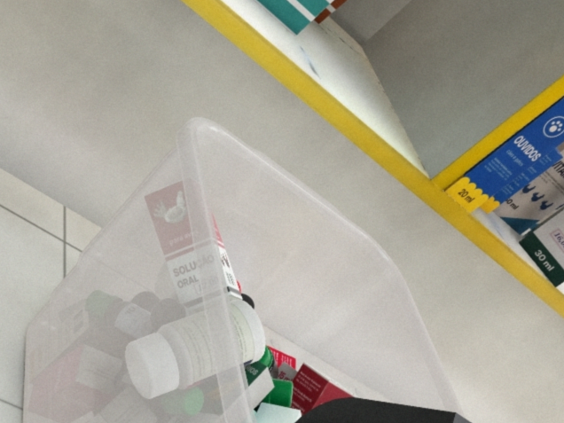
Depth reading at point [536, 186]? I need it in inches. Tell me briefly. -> Point [536, 186] lies at roughly 31 inches from the camera.
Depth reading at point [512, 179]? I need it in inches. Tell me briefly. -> Point [512, 179] lies at roughly 27 inches from the camera.
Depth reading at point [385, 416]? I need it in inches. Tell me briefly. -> Point [385, 416] lies at roughly 10 inches from the camera.
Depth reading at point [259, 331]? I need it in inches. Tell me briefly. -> Point [259, 331] lies at roughly 23 inches from the camera.
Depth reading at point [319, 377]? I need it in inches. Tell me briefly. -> Point [319, 377] lies at roughly 27 inches from the camera.
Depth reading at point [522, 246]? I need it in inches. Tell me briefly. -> Point [522, 246] lies at roughly 31 inches from the camera.
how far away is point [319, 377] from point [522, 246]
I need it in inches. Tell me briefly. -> The 3D distance between point [522, 246] and point [319, 377] comes to 9 inches.
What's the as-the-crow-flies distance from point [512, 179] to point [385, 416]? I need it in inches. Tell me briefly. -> Measured in 3D, the distance from point [512, 179] to point [385, 416] is 18 inches.
